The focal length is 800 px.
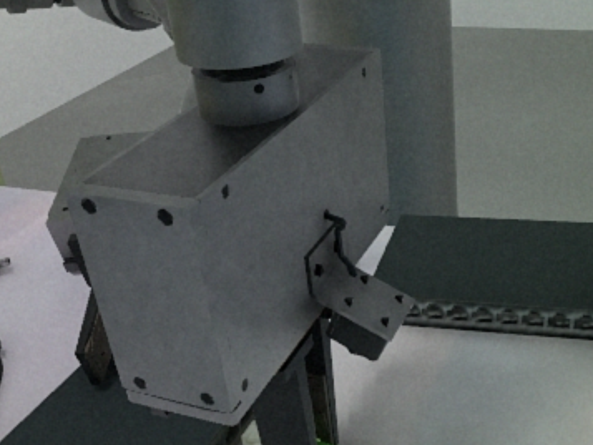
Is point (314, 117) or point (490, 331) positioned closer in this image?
point (314, 117)

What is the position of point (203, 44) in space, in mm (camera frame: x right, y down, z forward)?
(-29, -56, 263)

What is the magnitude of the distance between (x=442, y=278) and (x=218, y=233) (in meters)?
0.254

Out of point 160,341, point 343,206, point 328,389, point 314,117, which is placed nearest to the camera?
point 160,341

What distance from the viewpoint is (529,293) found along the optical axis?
0.444m

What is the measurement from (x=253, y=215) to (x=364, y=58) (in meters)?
0.103

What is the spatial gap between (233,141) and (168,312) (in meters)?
0.059

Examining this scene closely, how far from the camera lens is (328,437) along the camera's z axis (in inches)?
14.66

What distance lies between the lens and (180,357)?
261 mm

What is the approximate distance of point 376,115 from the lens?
346 mm

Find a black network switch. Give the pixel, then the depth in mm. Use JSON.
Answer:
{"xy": [577, 269], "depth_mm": 458}

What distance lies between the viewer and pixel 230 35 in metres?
0.260

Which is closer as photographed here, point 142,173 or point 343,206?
point 142,173

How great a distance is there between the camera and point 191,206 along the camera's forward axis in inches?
9.06

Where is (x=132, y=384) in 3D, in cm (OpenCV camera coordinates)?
(-5.6, 5.6, 28.0)

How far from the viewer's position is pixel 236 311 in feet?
0.848

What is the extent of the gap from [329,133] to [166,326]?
98 millimetres

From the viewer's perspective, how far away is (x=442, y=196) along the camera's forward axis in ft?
2.838
